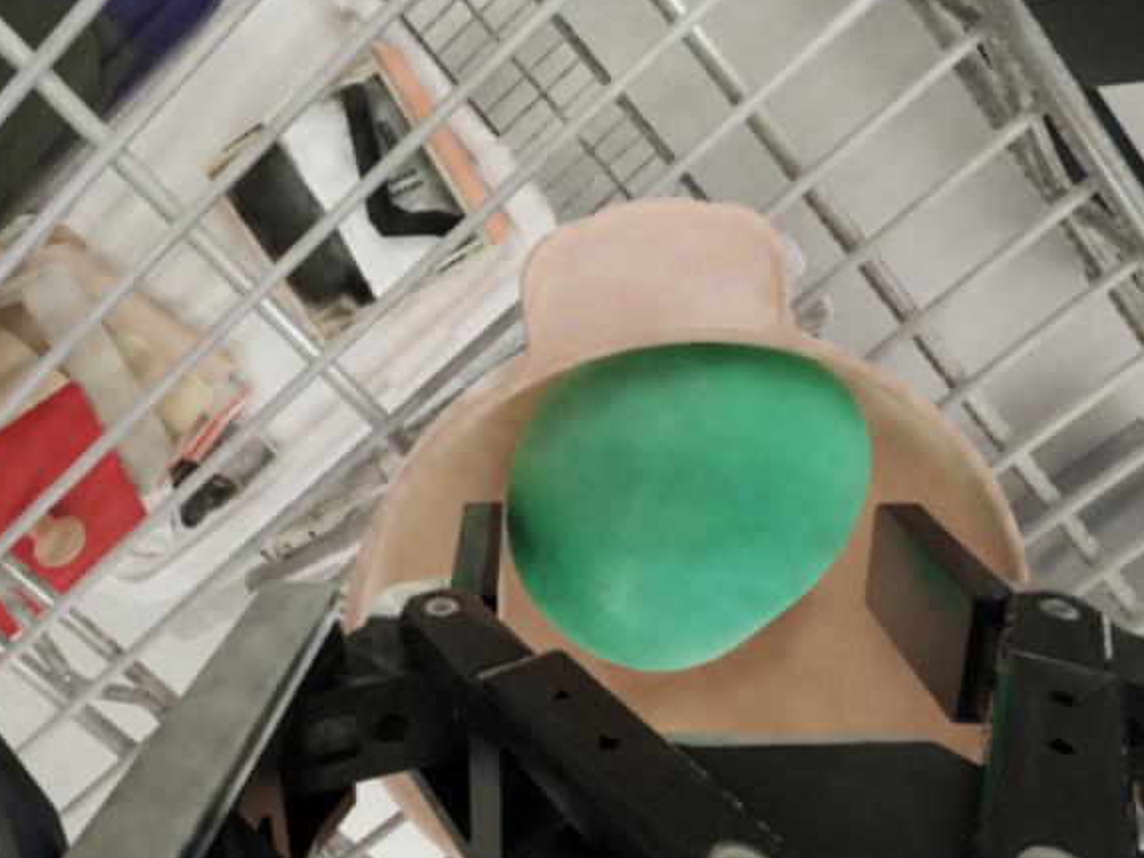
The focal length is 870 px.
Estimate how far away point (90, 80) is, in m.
0.486
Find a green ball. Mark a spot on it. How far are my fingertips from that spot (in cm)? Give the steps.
Where the fingertips would meet: pixel (678, 535), depth ≈ 17.1 cm
Green ball: pixel (665, 506), depth ≈ 13.1 cm
Forward = object depth - fingertip depth = 13.1 - 17.1 = -4.0 cm
Right of the fingertips ≈ -0.9 cm
Down from the fingertips ≈ -0.9 cm
Total distance = √(forward² + right² + down²) = √((-4.0)² + (-0.9)² + (-0.9)²) = 4.2 cm
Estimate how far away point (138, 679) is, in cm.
24.6
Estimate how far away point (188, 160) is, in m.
0.581
